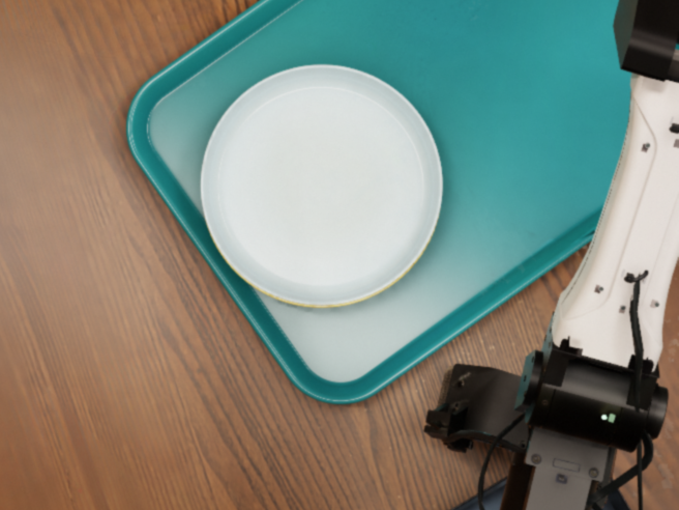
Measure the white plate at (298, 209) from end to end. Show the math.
Real size ≈ 18.5 cm
Edge pixels: (236, 270), (406, 99)
Apparent size = √((406 - 236)² + (270 - 99)²) = 241 px
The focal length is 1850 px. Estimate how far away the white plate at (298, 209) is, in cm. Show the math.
Distance = focal length × real size / apparent size = 1850 × 18.5 / 241 = 142.0 cm
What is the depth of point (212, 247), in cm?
143.3
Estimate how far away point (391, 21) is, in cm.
145.6
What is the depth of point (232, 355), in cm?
143.5
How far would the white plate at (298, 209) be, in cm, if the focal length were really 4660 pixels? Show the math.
Distance = focal length × real size / apparent size = 4660 × 18.5 / 241 = 357.7 cm
